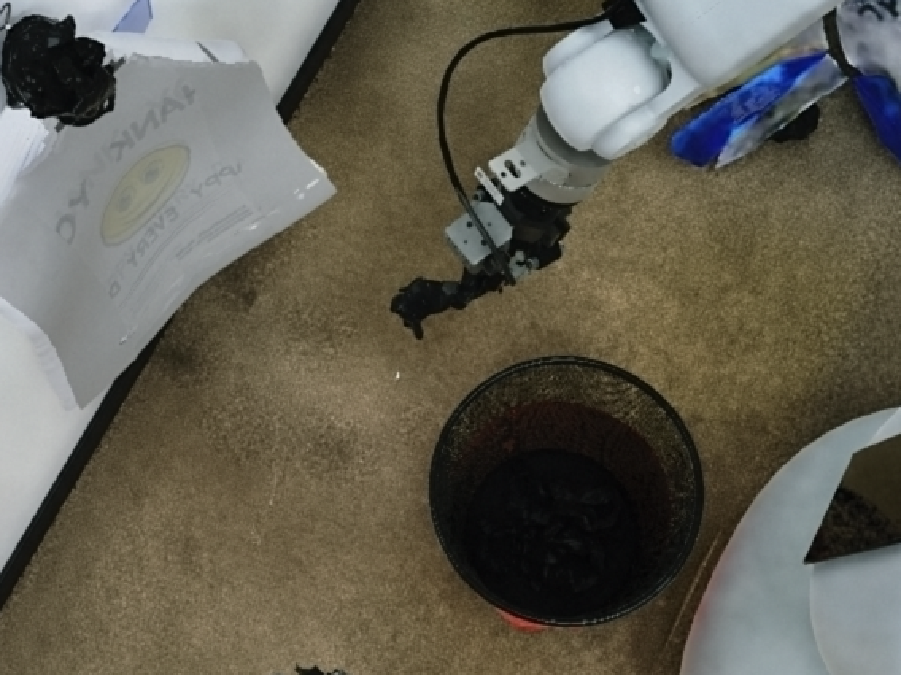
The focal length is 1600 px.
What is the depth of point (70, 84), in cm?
111.5
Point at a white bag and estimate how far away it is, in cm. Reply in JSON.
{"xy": [135, 223], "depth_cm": 137.8}
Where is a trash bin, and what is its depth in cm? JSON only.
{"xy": [518, 437], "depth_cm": 158.7}
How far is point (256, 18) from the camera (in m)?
1.563
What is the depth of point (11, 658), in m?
1.627
